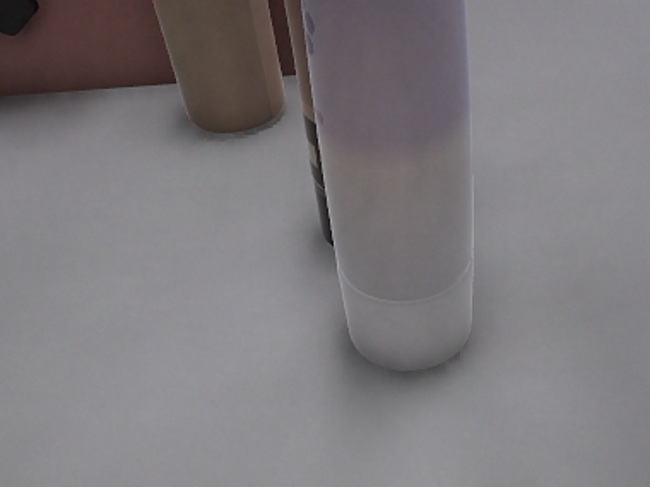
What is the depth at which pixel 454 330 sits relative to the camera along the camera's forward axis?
126mm

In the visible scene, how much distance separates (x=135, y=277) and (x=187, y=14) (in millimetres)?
71

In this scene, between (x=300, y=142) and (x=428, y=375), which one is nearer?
(x=428, y=375)

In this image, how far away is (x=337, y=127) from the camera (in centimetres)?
9.7

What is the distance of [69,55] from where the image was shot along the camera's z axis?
23.1 cm

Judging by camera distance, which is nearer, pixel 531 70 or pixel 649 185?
pixel 649 185

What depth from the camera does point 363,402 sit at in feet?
0.415

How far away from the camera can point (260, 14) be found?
0.189m

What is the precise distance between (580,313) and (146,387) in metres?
0.088

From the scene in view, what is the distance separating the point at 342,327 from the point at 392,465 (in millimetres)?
34

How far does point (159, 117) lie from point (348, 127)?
13.8 cm

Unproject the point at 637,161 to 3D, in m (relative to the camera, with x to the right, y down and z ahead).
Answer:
(0.082, -0.022, 0.170)

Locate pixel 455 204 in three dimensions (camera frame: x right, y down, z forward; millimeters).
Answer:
(21, -6, 107)

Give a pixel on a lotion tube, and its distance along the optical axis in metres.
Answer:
[375,147], 0.096 metres

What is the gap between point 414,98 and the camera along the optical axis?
0.091 m

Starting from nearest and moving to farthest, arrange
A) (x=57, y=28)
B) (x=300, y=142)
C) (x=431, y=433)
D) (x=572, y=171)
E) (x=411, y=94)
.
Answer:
(x=411, y=94) → (x=431, y=433) → (x=572, y=171) → (x=300, y=142) → (x=57, y=28)

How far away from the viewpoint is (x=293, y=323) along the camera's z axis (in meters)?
0.144

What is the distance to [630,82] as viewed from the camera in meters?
0.201
